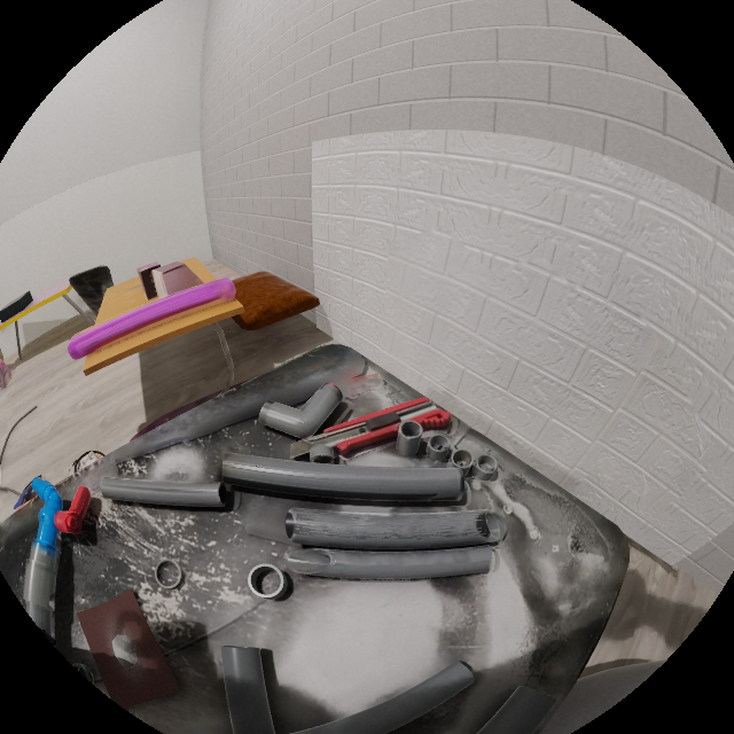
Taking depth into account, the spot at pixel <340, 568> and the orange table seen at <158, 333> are 20.2in apart.
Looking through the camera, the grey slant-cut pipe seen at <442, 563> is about 6.5in away.
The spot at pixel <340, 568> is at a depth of 6.4in.
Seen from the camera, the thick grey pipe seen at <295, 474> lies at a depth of 8.4in.
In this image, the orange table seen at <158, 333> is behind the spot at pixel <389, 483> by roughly 9.3in.
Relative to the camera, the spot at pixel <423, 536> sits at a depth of 7.0in.
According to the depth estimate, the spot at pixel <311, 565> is 7.0in from the camera.
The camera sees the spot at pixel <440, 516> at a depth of 7.5in.
